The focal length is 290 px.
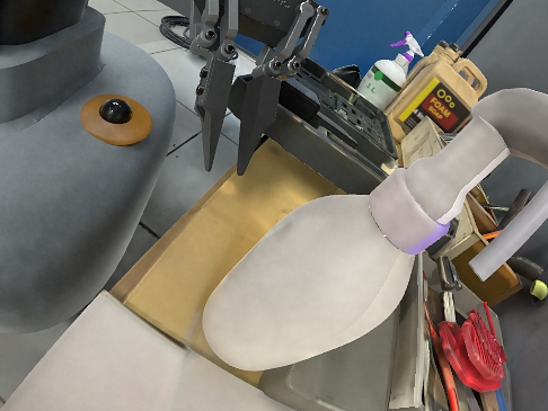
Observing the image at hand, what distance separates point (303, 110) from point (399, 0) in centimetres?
120.3

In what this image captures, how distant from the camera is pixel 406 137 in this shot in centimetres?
67.8

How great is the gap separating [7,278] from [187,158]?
56.5cm

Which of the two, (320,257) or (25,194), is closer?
(320,257)

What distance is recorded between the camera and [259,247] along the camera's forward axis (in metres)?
0.134

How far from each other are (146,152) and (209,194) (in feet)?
0.392

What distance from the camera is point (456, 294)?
282mm

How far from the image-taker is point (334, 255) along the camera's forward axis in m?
0.102

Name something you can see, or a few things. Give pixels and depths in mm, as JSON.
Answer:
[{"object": "black coiled hose", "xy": [173, 20], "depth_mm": 1152}, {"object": "white spray bottle", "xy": [390, 79], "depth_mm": 643}, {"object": "white plastic bottle", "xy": [352, 286], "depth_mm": 99}, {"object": "tan plastic jerrycan", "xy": [442, 76], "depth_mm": 576}]

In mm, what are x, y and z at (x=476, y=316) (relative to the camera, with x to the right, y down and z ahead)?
(163, 95, 181)

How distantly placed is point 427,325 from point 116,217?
32.0 cm

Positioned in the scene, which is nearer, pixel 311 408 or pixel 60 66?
pixel 311 408

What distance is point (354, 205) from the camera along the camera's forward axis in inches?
4.33

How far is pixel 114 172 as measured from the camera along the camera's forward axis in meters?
0.267

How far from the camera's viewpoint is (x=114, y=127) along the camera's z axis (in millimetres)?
283

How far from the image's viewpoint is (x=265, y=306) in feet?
0.392

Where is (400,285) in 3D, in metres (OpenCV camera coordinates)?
(0.050, 0.033, 0.104)

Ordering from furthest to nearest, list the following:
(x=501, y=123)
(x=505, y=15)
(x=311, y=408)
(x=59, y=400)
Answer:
(x=505, y=15) > (x=311, y=408) > (x=59, y=400) > (x=501, y=123)
